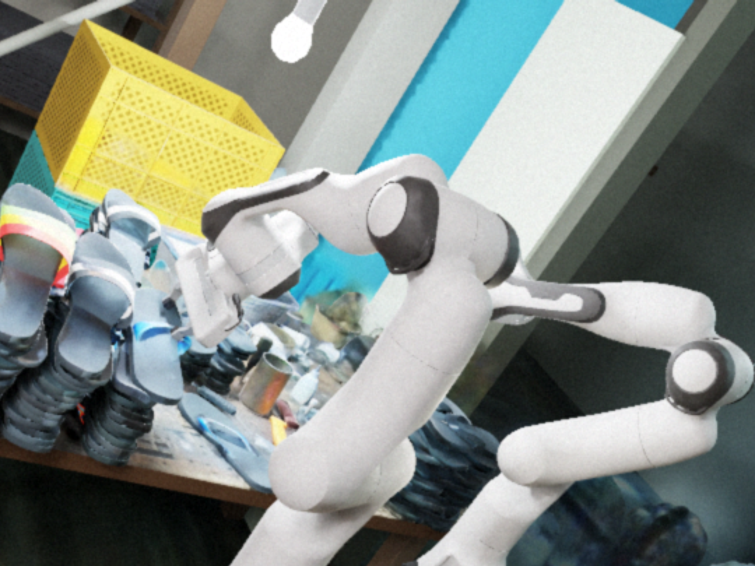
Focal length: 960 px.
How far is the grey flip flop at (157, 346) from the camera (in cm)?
167.2
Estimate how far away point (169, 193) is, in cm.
239.3
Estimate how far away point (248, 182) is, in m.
2.453
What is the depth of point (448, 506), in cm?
206.4
